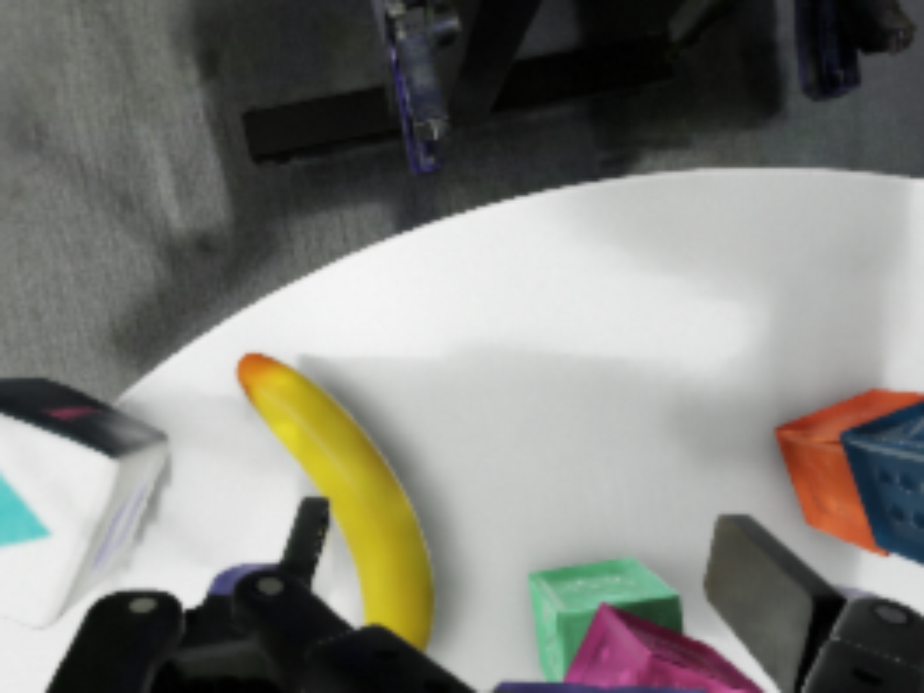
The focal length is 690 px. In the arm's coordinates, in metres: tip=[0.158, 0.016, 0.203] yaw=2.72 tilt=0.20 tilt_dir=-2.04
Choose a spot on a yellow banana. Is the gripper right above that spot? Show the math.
Yellow banana: at (323, 449)
Spot straight below the gripper: (441, 428)
Offset right in the picture ≈ -0.056 m
Offset up in the picture ≈ -0.007 m
Picture right, in the arm's axes = (cos(yaw), sin(yaw)) = (cos(2.72), sin(2.72)) = (-0.912, 0.409)
Picture up, in the arm's axes = (-sin(yaw), cos(yaw)) = (-0.409, -0.912)
Move = offset right · picture right + offset up · picture up = -0.056 · (-0.912, 0.409) + (-0.007) · (-0.409, -0.912) = (0.054, -0.017) m
Target = tip + move = (0.158, 0.016) + (0.054, -0.017) = (0.212, -0.001) m
Distance to move = √(0.054² + (-0.017)²) = 0.057 m
Lined up (within 0.02 m)? 0.057 ≥ 0.02, so no
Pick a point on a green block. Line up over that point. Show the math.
Green block: at (624, 582)
Spot straight below the gripper: (441, 428)
Offset right in the picture ≈ 0.087 m
Offset up in the picture ≈ -0.066 m
Picture right, in the arm's axes = (cos(yaw), sin(yaw)) = (cos(2.72), sin(2.72)) = (-0.912, 0.409)
Picture up, in the arm's axes = (-sin(yaw), cos(yaw)) = (-0.409, -0.912)
Move = offset right · picture right + offset up · picture up = 0.087 · (-0.912, 0.409) + (-0.066) · (-0.409, -0.912) = (-0.052, 0.096) m
Target = tip + move = (0.158, 0.016) + (-0.052, 0.096) = (0.106, 0.112) m
Distance to move = √((-0.052)² + 0.096²) = 0.109 m
Lined up before moving (within 0.02 m)? 0.109 ≥ 0.02, so no
